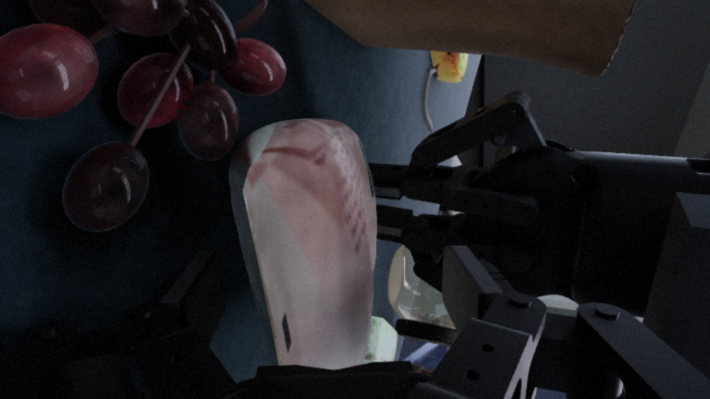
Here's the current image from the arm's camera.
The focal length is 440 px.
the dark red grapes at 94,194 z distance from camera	4.0 inches
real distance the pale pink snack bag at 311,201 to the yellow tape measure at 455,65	16.6 inches
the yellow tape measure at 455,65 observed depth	19.4 inches
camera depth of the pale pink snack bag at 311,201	4.7 inches
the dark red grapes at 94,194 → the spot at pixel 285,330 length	2.2 inches
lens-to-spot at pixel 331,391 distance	3.2 inches
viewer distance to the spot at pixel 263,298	5.2 inches
